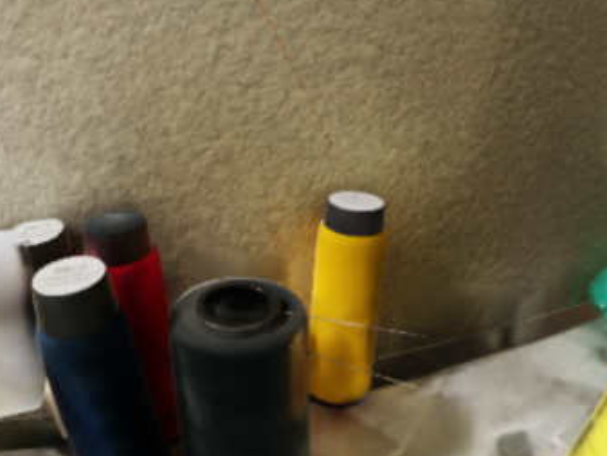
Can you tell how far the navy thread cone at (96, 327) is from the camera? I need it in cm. 14.3
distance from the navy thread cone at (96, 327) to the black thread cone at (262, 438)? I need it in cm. 7.9
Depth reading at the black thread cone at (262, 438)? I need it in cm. 16.5
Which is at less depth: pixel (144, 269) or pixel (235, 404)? pixel (235, 404)
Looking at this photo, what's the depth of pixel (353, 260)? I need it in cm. 22.3
